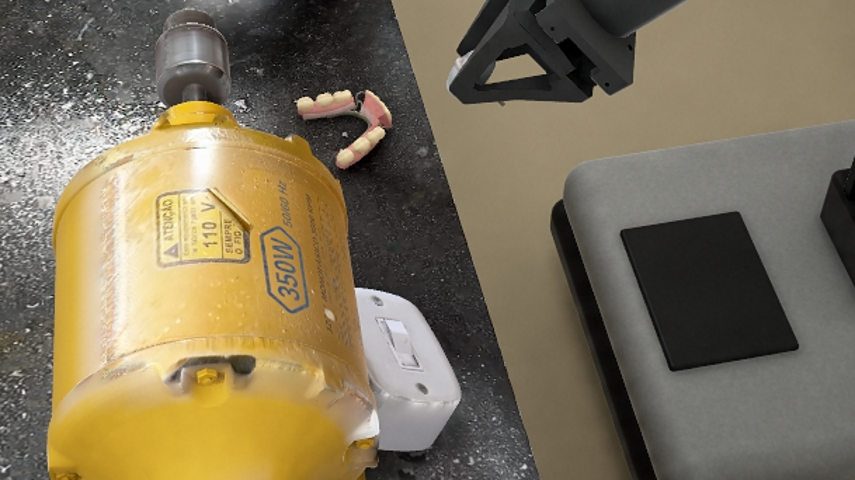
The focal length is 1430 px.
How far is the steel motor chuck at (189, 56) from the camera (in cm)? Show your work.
Physical size ≈ 3.9 cm
Edge pixels: (154, 58), (228, 54)
Size in pixels = √((228 − 154)² + (58 − 54)²) = 74 px
Depth = focal length × physical size / size in pixels = 1430 × 3.9 / 74 = 75.4 cm
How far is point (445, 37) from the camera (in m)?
2.22
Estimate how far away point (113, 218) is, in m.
0.62
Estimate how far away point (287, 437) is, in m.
0.58
